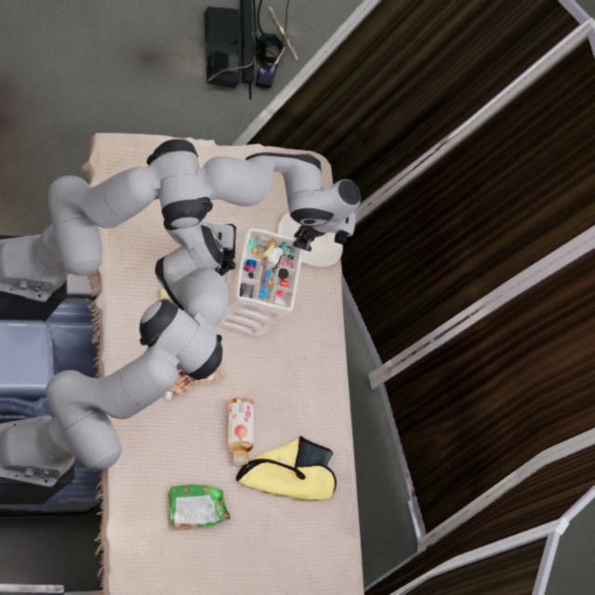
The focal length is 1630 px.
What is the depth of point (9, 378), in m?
4.211
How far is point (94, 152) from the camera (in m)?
4.543
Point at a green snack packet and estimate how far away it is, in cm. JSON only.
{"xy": [188, 505], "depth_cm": 429.5}
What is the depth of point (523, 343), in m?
4.459
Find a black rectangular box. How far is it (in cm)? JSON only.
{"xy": [220, 50], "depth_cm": 561.9}
